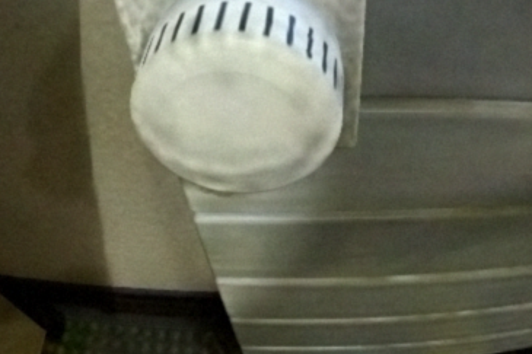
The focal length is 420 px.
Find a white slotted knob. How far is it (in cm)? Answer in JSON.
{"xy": [267, 76], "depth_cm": 10.0}
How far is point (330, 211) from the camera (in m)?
0.222
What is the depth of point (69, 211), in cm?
43.2
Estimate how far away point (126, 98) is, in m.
0.314
